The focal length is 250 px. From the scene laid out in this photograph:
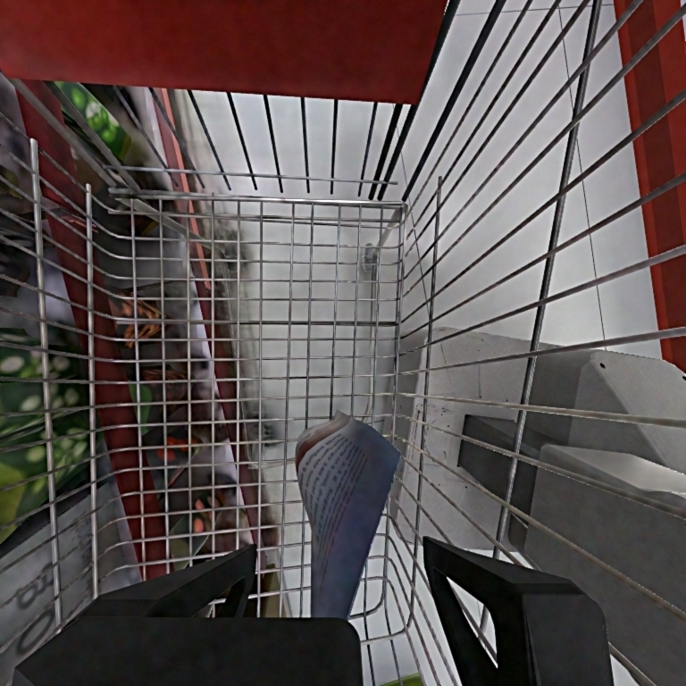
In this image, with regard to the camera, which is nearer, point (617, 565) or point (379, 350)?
point (617, 565)

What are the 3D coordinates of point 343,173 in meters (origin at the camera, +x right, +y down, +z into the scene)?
(0.001, -0.517, 0.765)

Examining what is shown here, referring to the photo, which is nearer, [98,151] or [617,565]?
[617,565]

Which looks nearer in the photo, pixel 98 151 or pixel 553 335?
pixel 98 151

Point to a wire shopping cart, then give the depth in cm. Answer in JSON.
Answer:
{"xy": [70, 47], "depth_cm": 15.0}

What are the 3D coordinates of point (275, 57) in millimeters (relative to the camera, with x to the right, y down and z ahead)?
(-43, -180, 158)

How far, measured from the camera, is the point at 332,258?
2.523 feet

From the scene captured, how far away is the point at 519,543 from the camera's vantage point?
0.55 metres

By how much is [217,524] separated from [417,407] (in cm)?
56.3

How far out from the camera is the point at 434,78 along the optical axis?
2.572 feet

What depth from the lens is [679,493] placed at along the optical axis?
0.24 meters

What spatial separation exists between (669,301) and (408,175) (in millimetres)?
980

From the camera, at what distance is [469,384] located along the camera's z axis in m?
0.57

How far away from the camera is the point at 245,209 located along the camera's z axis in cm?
73.9

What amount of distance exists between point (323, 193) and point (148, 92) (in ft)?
1.46

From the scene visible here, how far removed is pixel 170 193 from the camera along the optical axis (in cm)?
28.7

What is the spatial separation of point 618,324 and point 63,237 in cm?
140.0

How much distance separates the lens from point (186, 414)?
0.60 meters
